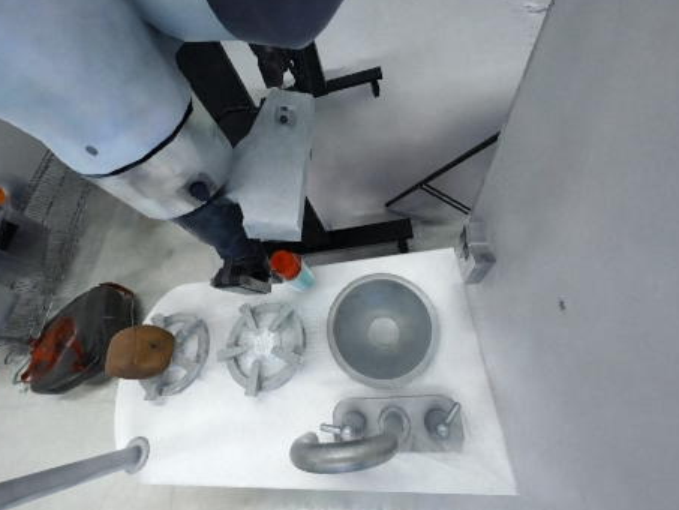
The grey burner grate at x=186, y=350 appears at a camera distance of 43.4 centimeters.
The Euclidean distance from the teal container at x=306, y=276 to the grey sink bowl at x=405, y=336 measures 18.8 centimeters.
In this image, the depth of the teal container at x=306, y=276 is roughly 40.4 centimeters.
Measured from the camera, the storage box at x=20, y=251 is 101.7 centimeters away.
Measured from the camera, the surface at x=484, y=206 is 26.1 centimeters away.
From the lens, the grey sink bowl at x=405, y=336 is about 42.3 centimeters away.
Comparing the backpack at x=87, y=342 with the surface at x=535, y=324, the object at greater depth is the backpack at x=87, y=342.
